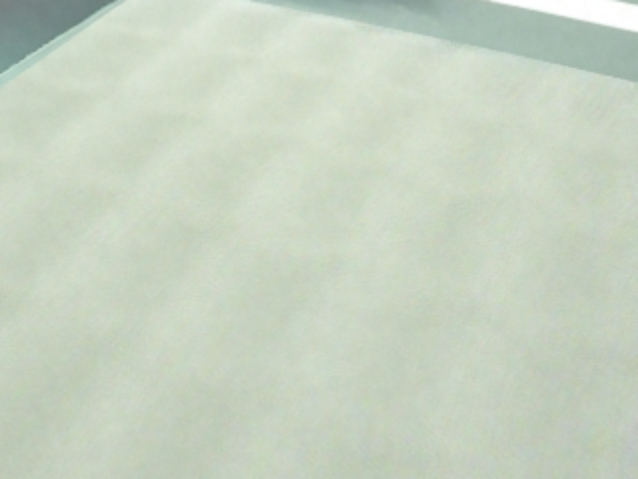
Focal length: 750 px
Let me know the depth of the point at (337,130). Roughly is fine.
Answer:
It's roughly 0.23 m from the lens.
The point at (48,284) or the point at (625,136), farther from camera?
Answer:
The point at (625,136), by depth.
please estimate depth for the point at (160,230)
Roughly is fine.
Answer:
About 0.18 m from the camera.
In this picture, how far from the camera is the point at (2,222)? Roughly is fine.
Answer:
It's roughly 0.18 m from the lens.
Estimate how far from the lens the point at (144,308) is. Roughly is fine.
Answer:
It's 0.16 m away.
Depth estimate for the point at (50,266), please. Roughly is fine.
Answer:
Close to 0.17 m.
